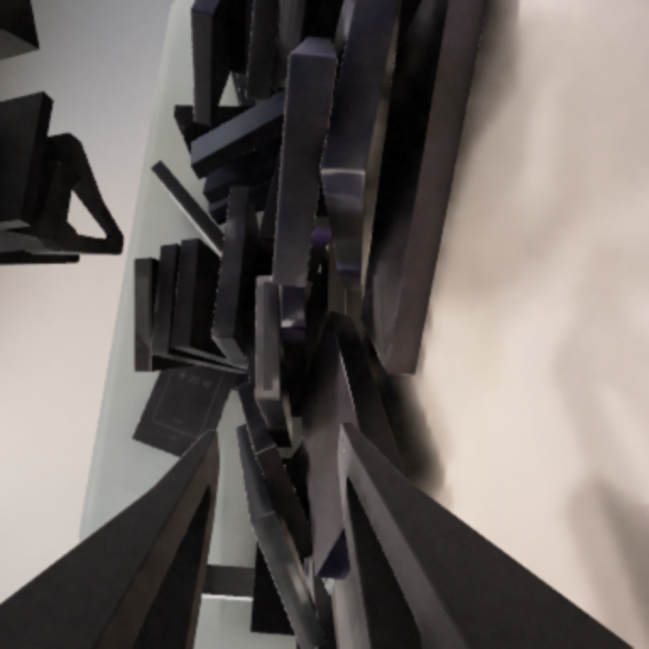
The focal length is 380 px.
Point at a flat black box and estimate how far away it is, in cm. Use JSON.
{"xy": [301, 203], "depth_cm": 16.3}
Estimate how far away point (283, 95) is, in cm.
41.7
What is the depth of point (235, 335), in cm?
30.2
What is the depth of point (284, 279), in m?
0.188
